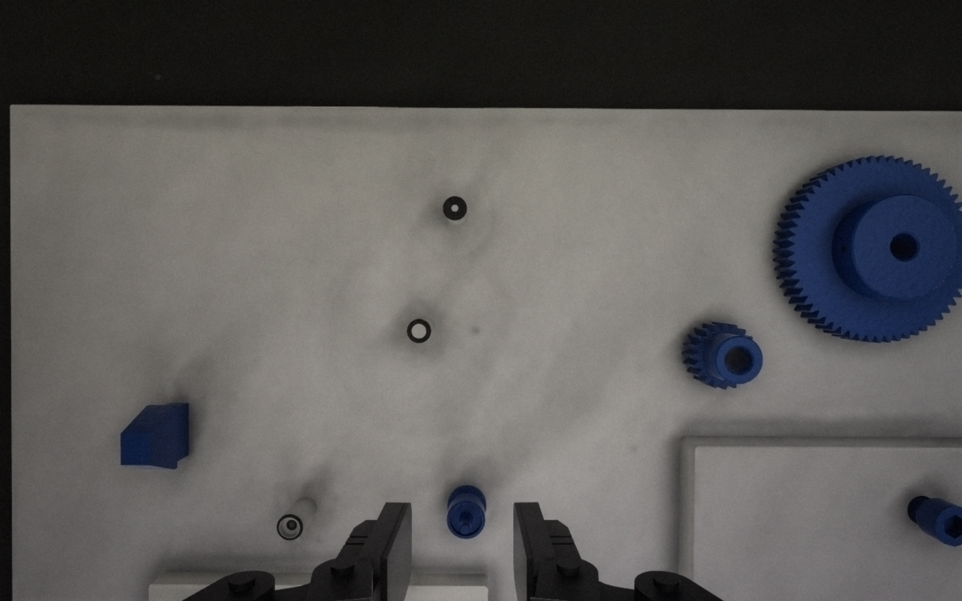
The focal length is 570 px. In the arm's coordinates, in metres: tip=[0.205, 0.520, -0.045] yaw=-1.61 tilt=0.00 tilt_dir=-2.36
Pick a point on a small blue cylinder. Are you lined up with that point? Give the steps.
Small blue cylinder: pixel (467, 506)
Spot straight below the gripper: (464, 505)
Error right in the image ≈ 0.001 m
Error up in the image ≈ -0.001 m
Image right, in the arm's axes = (cos(yaw), sin(yaw)) = (cos(-1.61), sin(-1.61)) = (-0.039, -0.999)
Image up, in the arm's axes = (-sin(yaw), cos(yaw)) = (0.999, -0.039)
Move = error right × image right + error up × image up = 0.001 × (-0.039, -0.999) + (-0.001) × (0.999, -0.039) = (-0.001, -0.001) m
New position = tip + move = (0.205, 0.520) + (-0.001, -0.001) = (0.204, 0.519) m
Distance to move = √((-0.001)² + (-0.001)²) = 0.001 m
Lined up (within 0.02 m)? 0.001 < 0.02, so yes
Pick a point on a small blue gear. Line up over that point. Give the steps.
Small blue gear: pixel (721, 353)
Spot straight below the gripper: (464, 505)
Error right in the image ≈ 0.080 m
Error up in the image ≈ 0.050 m
Image right, in the arm's axes = (cos(yaw), sin(yaw)) = (cos(-1.61), sin(-1.61)) = (-0.039, -0.999)
Image up, in the arm's axes = (-sin(yaw), cos(yaw)) = (0.999, -0.039)
Move = error right × image right + error up × image up = 0.080 × (-0.039, -0.999) + 0.050 × (0.999, -0.039) = (0.047, -0.082) m
New position = tip + move = (0.205, 0.520) + (0.047, -0.082) = (0.252, 0.438) m
Distance to move = √(0.047² + (-0.082)²) = 0.095 m
Lined up before the move (within 0.02 m)? 0.095 ≥ 0.02, so no
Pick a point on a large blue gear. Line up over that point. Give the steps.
Large blue gear: pixel (873, 217)
Spot straight below the gripper: (464, 505)
Error right in the image ≈ 0.127 m
Error up in the image ≈ 0.092 m
Image right, in the arm's axes = (cos(yaw), sin(yaw)) = (cos(-1.61), sin(-1.61)) = (-0.039, -0.999)
Image up, in the arm's axes = (-sin(yaw), cos(yaw)) = (0.999, -0.039)
Move = error right × image right + error up × image up = 0.127 × (-0.039, -0.999) + 0.092 × (0.999, -0.039) = (0.087, -0.130) m
New position = tip + move = (0.205, 0.520) + (0.087, -0.130) = (0.292, 0.390) m
Distance to move = √(0.087² + (-0.130)²) = 0.156 m
Lined up before the move (within 0.02 m)? 0.156 ≥ 0.02, so no
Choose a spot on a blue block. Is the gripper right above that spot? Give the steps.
Blue block: pixel (153, 428)
Spot straight below the gripper: (464, 505)
Error right in the image ≈ -0.094 m
Error up in the image ≈ 0.027 m
Image right, in the arm's axes = (cos(yaw), sin(yaw)) = (cos(-1.61), sin(-1.61)) = (-0.039, -0.999)
Image up, in the arm's axes = (-sin(yaw), cos(yaw)) = (0.999, -0.039)
Move = error right × image right + error up × image up = -0.094 × (-0.039, -0.999) + 0.027 × (0.999, -0.039) = (0.031, 0.093) m
New position = tip + move = (0.205, 0.520) + (0.031, 0.093) = (0.236, 0.613) m
Distance to move = √(0.031² + 0.093²) = 0.098 m
Lined up (within 0.02 m)? 0.098 ≥ 0.02, so no
